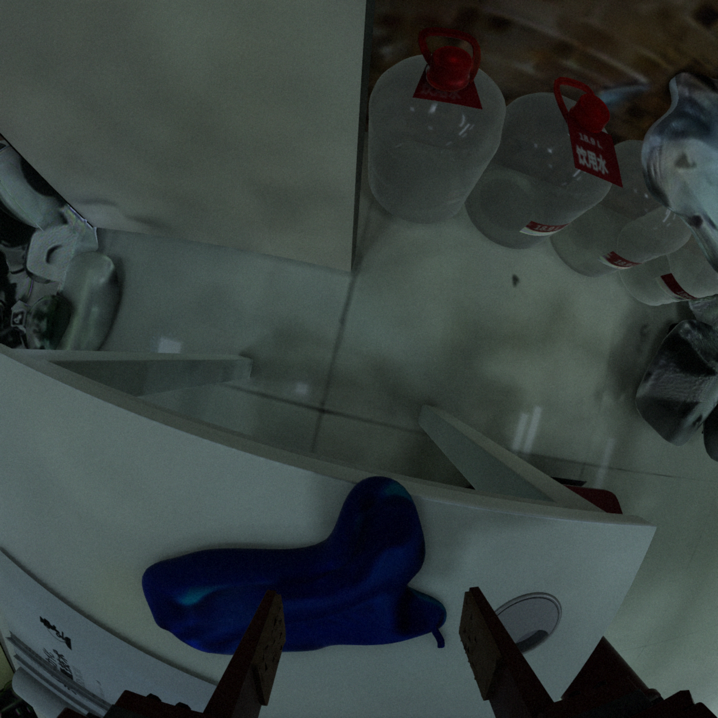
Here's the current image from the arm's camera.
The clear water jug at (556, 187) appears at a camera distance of 59.1cm.
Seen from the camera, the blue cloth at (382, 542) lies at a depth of 18.4cm.
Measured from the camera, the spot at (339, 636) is 18.4cm away.
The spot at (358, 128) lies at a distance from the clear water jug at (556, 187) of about 40.3cm.
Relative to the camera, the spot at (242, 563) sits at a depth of 18.2cm.
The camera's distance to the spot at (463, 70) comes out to 47.0cm.
